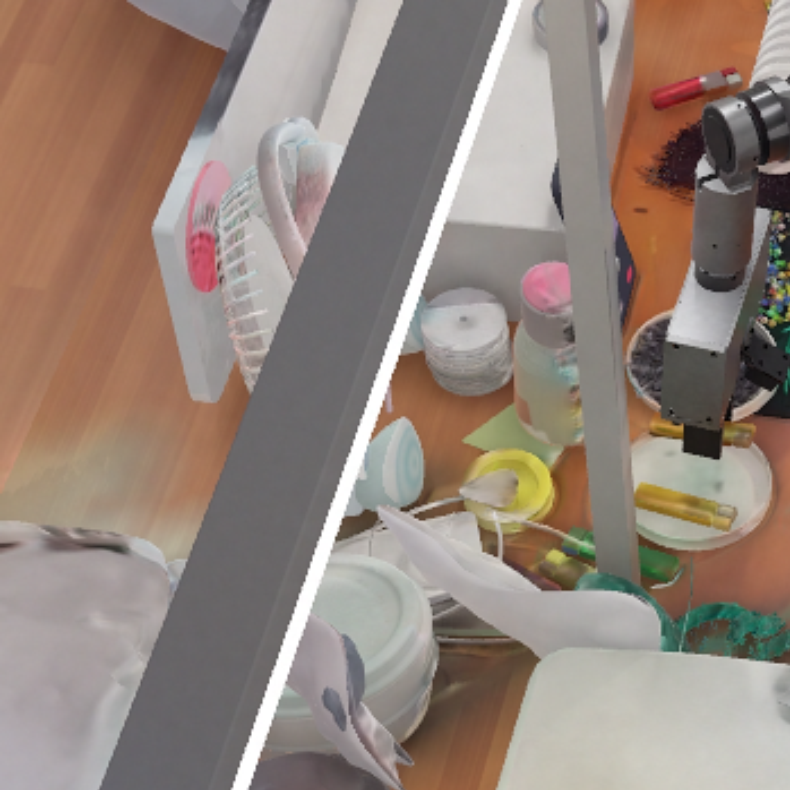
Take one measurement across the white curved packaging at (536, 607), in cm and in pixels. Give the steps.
Real size ≈ 17.5 cm
Opposite edges: (412, 563), (658, 651)
Apparent size = sqrt((658 - 412)^2 + (651 - 563)^2) = 261 px
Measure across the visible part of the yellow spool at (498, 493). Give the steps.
Real size ≈ 6.7 cm
Opposite edges: (464, 505), (549, 477)
Apparent size = sqrt((549 - 464)^2 + (505 - 477)^2) = 89 px
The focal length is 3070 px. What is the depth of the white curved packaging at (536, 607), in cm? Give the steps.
Depth = focal length * real size / apparent size = 3070 * 17.5 / 261 = 205.8 cm
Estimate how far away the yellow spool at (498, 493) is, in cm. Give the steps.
Depth = focal length * real size / apparent size = 3070 * 6.7 / 89 = 231.1 cm
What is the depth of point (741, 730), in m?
1.984
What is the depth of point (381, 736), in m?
1.923
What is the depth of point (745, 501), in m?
2.266
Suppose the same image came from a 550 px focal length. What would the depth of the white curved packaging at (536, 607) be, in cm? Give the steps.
Depth = focal length * real size / apparent size = 550 * 17.5 / 261 = 36.9 cm
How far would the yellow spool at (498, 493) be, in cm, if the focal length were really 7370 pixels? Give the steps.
Depth = focal length * real size / apparent size = 7370 * 6.7 / 89 = 554.8 cm
